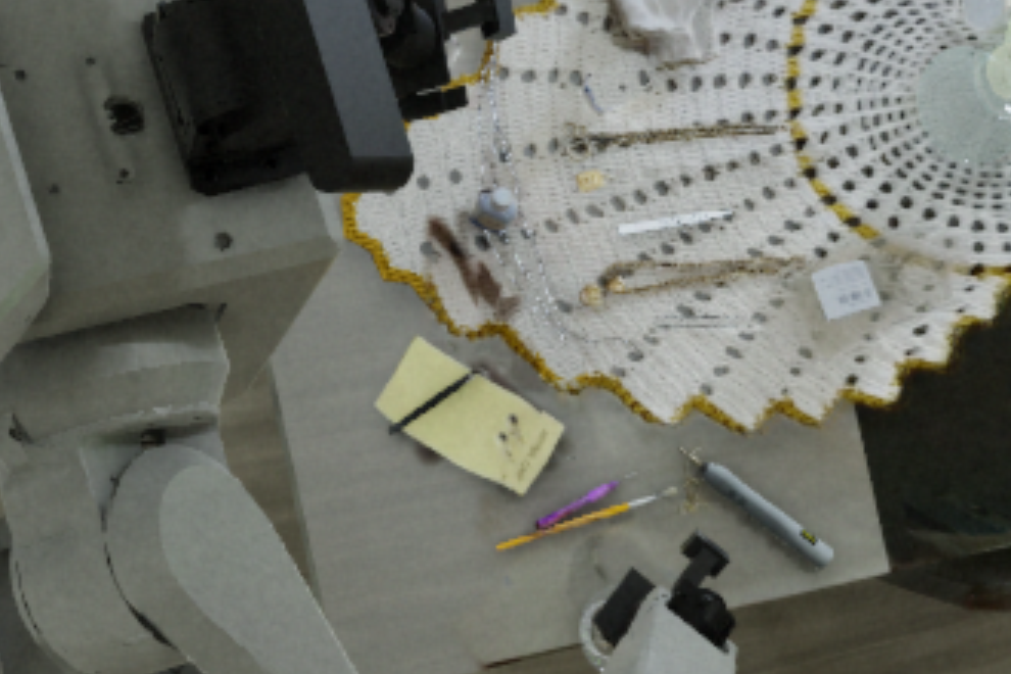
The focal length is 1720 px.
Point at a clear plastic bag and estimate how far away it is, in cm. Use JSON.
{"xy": [810, 304], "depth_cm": 194.9}
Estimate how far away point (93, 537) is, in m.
0.917
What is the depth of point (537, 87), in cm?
187.0
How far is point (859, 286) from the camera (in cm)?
197.2
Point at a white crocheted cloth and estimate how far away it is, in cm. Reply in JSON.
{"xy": [470, 286], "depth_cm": 181.6}
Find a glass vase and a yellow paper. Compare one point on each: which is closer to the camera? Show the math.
Glass vase: at (957, 102), depth: about 199.9 cm
Yellow paper: at (491, 421), depth: about 180.6 cm
Compare the depths: 180.6 < 199.9
Answer: yellow paper
